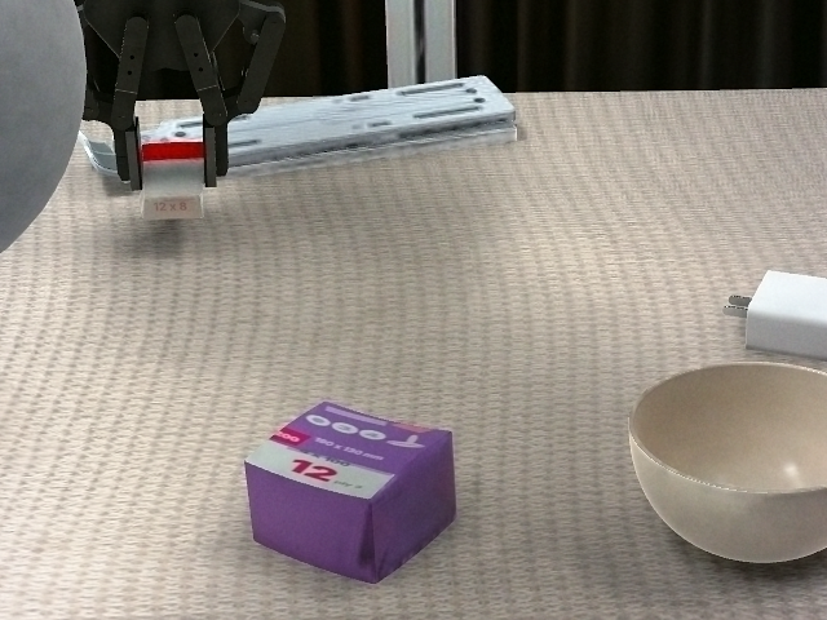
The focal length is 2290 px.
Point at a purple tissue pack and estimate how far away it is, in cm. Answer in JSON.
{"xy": [346, 461], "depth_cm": 99.3}
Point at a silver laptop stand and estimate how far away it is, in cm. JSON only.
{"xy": [304, 133], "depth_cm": 139.2}
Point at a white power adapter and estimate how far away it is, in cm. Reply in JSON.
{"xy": [772, 330], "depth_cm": 115.3}
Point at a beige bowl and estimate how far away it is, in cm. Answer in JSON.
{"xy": [706, 465], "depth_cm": 103.6}
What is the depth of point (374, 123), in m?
1.403
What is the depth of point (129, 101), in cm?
125.4
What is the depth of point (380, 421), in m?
1.027
